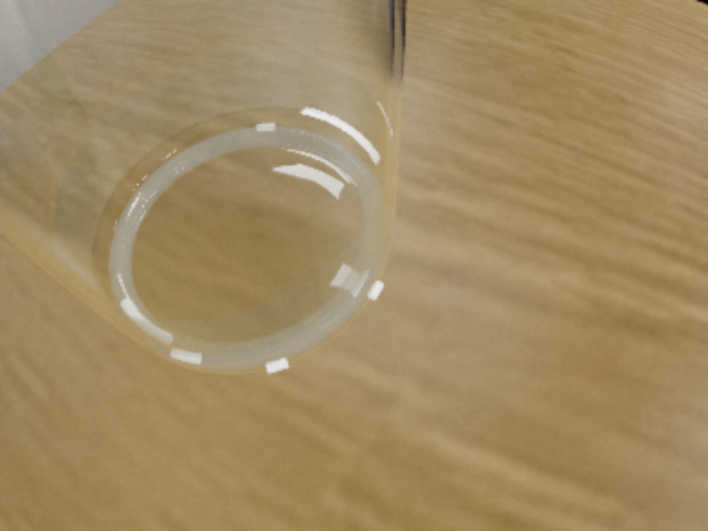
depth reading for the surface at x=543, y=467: 8.0 cm
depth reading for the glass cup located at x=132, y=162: 3.5 cm
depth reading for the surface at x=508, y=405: 8.8 cm
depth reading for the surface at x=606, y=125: 12.7 cm
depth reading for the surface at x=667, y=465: 7.6 cm
